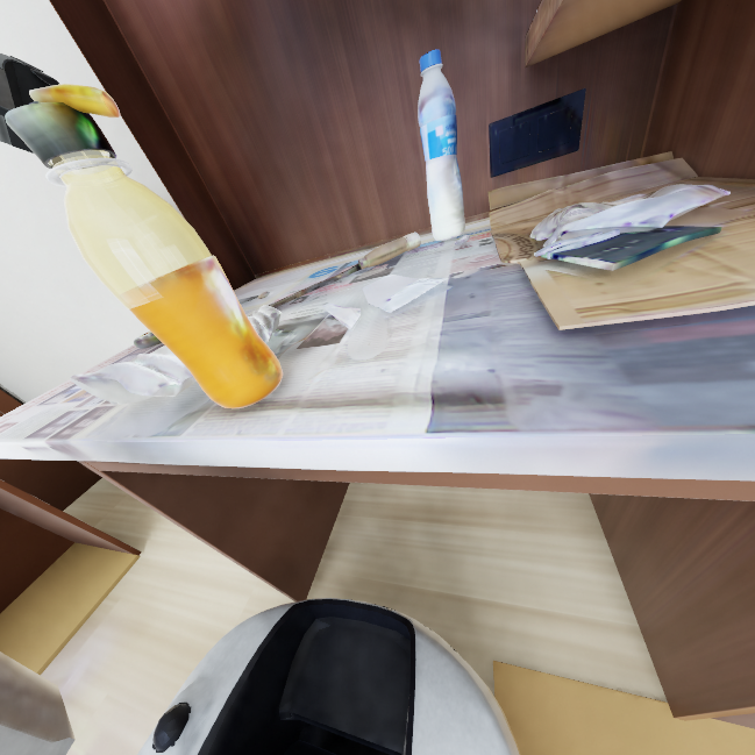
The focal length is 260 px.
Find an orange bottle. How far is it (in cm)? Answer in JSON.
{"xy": [156, 270], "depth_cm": 13.9}
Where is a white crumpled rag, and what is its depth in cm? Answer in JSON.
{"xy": [607, 215], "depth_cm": 22.2}
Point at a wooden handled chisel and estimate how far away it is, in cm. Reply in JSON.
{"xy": [377, 258], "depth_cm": 44.8}
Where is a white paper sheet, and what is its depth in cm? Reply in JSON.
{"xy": [410, 289], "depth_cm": 30.4}
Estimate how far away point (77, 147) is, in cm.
12.2
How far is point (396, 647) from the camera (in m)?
0.507
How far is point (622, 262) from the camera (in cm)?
18.1
